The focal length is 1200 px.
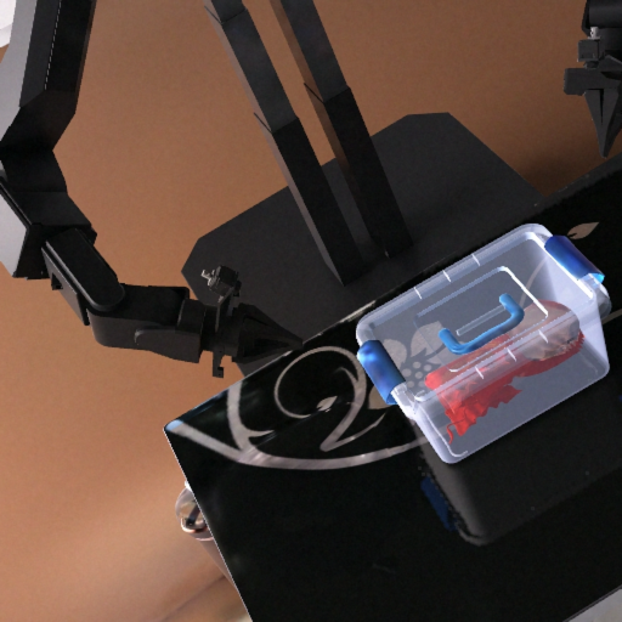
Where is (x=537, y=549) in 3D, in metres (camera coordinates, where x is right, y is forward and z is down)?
(0.262, 1.387, 0.276)

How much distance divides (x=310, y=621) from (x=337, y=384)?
366 mm

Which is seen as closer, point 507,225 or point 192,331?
point 192,331

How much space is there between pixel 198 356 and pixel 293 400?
0.263m

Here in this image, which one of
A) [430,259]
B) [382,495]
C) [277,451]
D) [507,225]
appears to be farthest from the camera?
[430,259]

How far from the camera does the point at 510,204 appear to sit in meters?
2.088

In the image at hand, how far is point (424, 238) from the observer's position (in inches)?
82.94

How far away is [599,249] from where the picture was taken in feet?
5.494

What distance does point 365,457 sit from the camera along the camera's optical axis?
1569mm

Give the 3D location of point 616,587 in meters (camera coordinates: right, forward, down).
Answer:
(0.337, 1.321, 0.305)

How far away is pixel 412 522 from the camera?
57.99 inches

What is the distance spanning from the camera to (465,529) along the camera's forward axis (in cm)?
144.0

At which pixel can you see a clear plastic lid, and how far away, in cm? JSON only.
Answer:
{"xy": [514, 280], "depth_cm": 150.6}

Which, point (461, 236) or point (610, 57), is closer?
point (610, 57)

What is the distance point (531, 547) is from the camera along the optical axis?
139.2 cm

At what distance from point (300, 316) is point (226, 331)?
0.660 m

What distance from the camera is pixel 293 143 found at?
1.887 meters

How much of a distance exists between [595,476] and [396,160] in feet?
3.279
